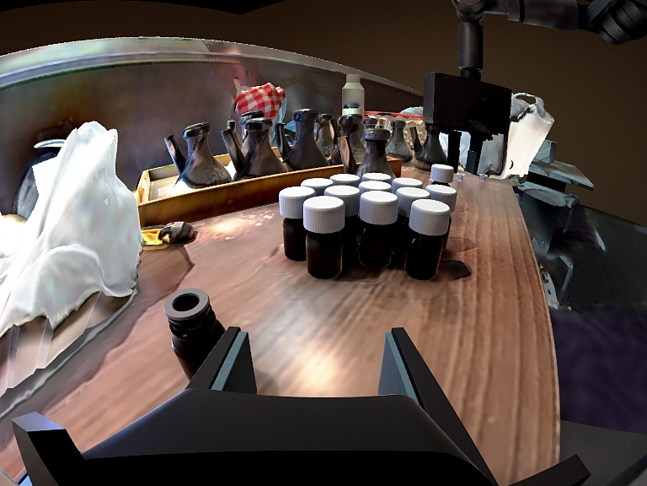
**Question:** How far are the spot at pixel 172,166 and the spot at pixel 435,86 from each other?
a) 99 centimeters
b) 47 centimeters
c) 210 centimeters
**Answer:** b

**Question:** Is it the case that the capped small dark bottle at 424,248 lies farther from the camera than the dark ceramic pot at 197,174?
a) No
b) Yes
**Answer:** a

**Question:** Give an estimate of the distance between the capped small dark bottle at 424,248 and the dark ceramic pot at 197,174.
a) 14 centimeters
b) 27 centimeters
**Answer:** b

**Question:** If you measured straight from the spot at pixel 461,47 to the spot at pixel 411,110 with a ruler, what would you get?
a) 15 centimeters
b) 63 centimeters
c) 131 centimeters
d) 31 centimeters
**Answer:** b

**Question:** How far is the spot at pixel 130,290 to the spot at pixel 515,4?
a) 119 centimeters
b) 56 centimeters
**Answer:** b

